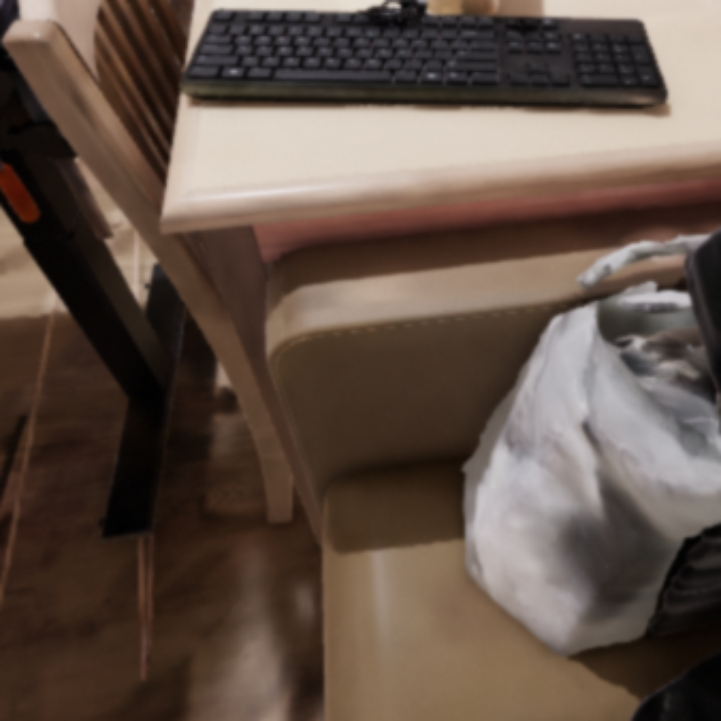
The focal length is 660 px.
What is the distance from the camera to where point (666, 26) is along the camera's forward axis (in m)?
0.666

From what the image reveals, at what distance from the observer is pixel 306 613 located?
43.89 inches

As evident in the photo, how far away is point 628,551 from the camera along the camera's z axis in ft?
1.516

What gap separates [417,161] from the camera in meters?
0.555

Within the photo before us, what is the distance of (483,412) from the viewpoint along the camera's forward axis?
2.224 feet

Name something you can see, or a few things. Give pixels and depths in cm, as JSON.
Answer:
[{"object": "black keyboard", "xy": [453, 47], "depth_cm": 62.0}, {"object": "white plastic bag", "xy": [615, 470], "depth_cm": 43.6}]

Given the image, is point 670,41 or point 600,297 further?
point 670,41

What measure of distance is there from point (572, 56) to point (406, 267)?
0.275m

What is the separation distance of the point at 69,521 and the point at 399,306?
93.2 cm

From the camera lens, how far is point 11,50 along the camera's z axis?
0.528m

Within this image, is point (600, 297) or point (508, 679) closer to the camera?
point (600, 297)

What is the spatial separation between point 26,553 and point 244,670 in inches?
17.04

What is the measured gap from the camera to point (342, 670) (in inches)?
24.48

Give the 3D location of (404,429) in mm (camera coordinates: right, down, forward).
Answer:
(50, 70, 689)

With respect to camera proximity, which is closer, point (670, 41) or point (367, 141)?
point (367, 141)

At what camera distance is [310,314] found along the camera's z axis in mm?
560

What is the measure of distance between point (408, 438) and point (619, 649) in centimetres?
28.3

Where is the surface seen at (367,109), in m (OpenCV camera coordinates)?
(0.010, -0.234, 0.606)
